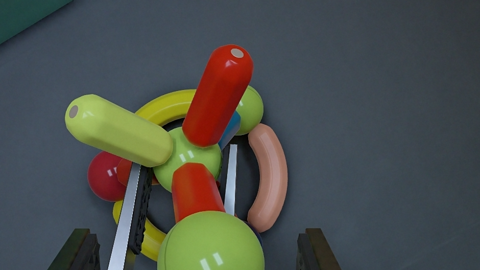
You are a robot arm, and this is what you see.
Question: What is the depth gap between the gripper fingertips and the curved stick at (264, 219), along the approach direction only?
Answer: 14.4 centimetres

Question: Teleop check — nudging the hand 6.7 centimetres forward, would it still be short of point (418, 225)?
Answer: Yes

Question: fingertips to point (68, 63), full move in tool frame pls
Answer: Left 10.0 centimetres, up 1.8 centimetres, forward 22.2 centimetres

Question: What is point (468, 38)'s position relative to the fingertips, in the tool frame?
Answer: Right 18.2 centimetres, up 3.4 centimetres, forward 22.8 centimetres

Question: sideways move needed to align with the curved stick at (264, 219)?
Answer: Right 3.4 centimetres

Question: How far does point (418, 225) sit to either side of the jaws?
Answer: Right 13.7 centimetres

